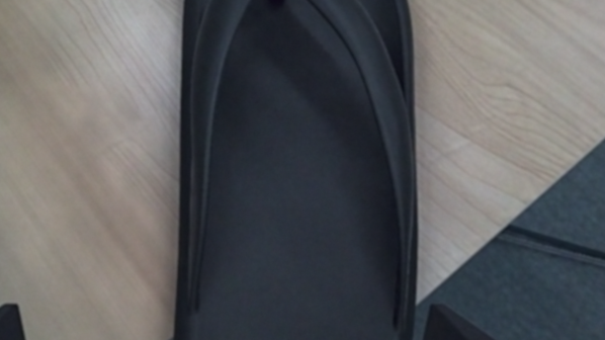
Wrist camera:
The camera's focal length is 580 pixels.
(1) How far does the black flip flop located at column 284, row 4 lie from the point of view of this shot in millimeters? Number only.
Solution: 290
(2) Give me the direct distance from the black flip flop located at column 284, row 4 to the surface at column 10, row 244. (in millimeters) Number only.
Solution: 174
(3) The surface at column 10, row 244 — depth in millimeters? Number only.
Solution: 251
